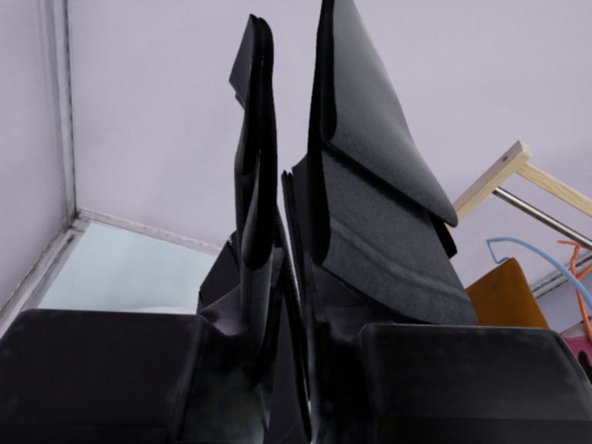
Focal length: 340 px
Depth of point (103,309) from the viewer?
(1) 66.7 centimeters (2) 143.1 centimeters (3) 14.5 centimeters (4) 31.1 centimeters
1
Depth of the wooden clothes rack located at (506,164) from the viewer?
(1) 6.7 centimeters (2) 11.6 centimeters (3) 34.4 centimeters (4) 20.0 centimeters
3
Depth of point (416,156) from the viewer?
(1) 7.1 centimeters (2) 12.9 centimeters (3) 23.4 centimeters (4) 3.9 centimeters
2
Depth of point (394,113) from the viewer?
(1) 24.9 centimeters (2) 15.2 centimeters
2
